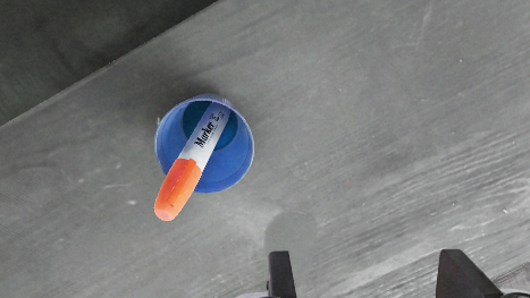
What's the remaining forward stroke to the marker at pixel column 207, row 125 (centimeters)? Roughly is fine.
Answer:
Around 24 cm
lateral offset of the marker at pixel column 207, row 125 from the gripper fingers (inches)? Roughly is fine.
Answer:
3 in left
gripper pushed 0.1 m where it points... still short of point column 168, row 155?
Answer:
Yes
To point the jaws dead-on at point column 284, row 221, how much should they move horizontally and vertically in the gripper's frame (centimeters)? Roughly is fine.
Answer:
2 cm left / 9 cm down
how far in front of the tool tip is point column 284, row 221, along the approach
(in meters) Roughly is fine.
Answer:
Around 0.30 m
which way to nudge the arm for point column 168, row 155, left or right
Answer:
Left
